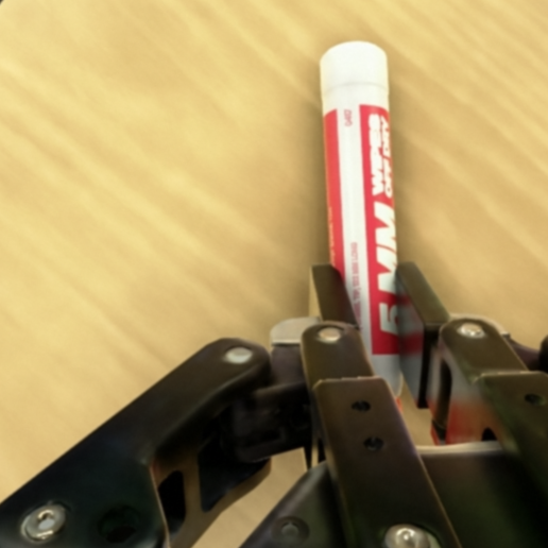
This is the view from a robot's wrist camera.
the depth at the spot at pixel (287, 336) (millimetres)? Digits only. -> 139
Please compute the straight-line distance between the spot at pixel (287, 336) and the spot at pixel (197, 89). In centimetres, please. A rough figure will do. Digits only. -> 9
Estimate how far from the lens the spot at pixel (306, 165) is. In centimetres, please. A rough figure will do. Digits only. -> 19
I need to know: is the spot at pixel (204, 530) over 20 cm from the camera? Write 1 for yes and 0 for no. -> 0
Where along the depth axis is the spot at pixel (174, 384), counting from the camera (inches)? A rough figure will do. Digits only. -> 4
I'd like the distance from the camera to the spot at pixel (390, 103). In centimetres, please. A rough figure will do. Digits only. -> 19
